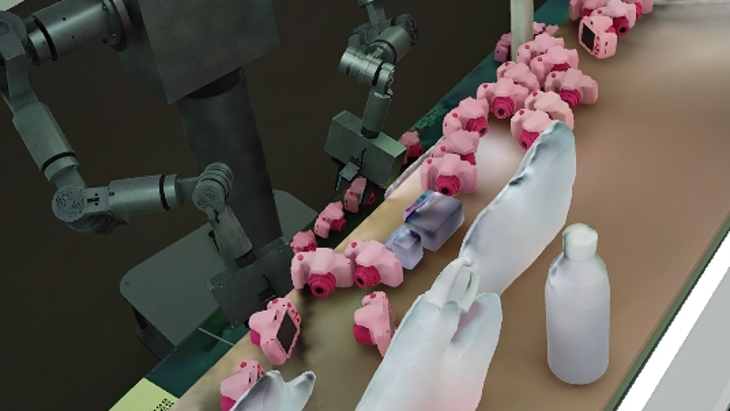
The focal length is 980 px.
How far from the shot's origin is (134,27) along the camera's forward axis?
1875 millimetres

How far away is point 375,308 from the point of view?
117.1 cm

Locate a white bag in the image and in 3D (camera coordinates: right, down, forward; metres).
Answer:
(440, 365), at (0.074, 0.157, 0.971)

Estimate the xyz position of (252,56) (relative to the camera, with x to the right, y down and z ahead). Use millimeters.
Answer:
(-232, -307, 2027)

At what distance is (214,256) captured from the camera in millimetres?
2571

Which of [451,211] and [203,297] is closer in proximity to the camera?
[451,211]

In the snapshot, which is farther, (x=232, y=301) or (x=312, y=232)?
(x=312, y=232)

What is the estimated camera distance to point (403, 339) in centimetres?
93.8

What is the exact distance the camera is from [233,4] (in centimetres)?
194.0

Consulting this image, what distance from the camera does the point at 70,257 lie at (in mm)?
3311

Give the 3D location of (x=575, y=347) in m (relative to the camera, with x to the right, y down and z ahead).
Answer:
(0.228, 0.154, 1.067)

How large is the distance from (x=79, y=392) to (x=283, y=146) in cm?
123.0

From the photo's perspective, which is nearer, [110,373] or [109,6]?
[109,6]

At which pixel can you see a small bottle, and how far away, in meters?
[587,332], 1.051 meters

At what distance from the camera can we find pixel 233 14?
6.396ft

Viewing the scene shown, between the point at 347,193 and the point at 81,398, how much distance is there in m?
1.21

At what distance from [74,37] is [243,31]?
1.139 ft

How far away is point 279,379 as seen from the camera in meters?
0.95

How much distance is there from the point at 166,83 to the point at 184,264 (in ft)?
2.49
